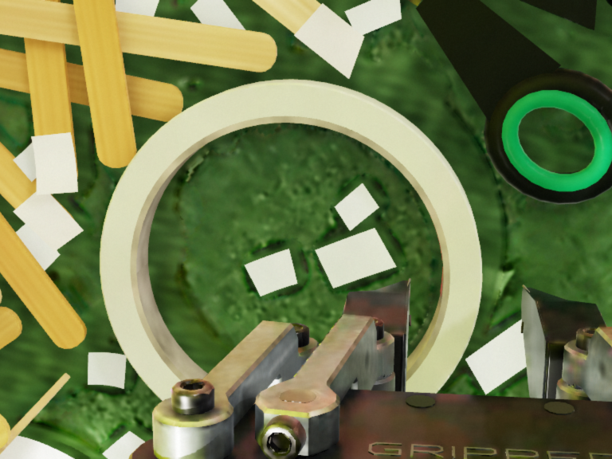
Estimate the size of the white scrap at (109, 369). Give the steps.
Real size ≈ 1.0 cm
Opposite edges: (87, 368), (125, 371)
Size in the image = √((125 - 87)² + (371 - 368)²) = 38 px
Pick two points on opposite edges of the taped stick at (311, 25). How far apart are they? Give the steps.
Real size ≈ 1.0 cm
Opposite edges: (300, 40), (326, 7)
Size in the image = √((326 - 300)² + (40 - 7)²) = 42 px
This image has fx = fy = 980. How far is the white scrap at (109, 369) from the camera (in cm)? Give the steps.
Distance = focal length · real size / size in the image = 980 · 1.0 / 38 = 25.8 cm
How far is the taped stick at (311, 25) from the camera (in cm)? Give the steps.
Distance = focal length · real size / size in the image = 980 · 1.0 / 42 = 23.3 cm
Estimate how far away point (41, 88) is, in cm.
24.5
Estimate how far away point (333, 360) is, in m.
0.140
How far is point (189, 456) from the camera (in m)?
0.120
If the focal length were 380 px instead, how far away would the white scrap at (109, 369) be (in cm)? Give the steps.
Distance = focal length · real size / size in the image = 380 · 1.0 / 38 = 10.0 cm
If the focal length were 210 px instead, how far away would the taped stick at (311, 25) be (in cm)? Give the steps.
Distance = focal length · real size / size in the image = 210 · 1.0 / 42 = 5.0 cm
